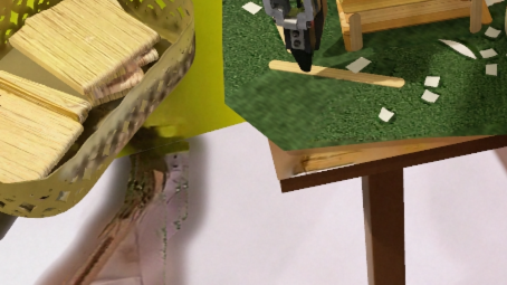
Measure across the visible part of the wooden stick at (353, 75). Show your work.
Real size ≈ 11.0 cm
Endpoints: (269, 64), (404, 83)
Size in the image = √((404 − 269)² + (83 − 64)²) = 136 px
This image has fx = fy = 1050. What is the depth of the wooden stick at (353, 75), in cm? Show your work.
Distance from the camera = focal length × real size ÷ size in the image = 1050 × 11.0 ÷ 136 = 84.9 cm
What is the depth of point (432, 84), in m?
0.81
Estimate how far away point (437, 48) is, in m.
0.84
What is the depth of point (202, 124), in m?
1.23
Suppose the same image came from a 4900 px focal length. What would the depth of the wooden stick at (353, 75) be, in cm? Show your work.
Distance from the camera = focal length × real size ÷ size in the image = 4900 × 11.0 ÷ 136 = 396.3 cm
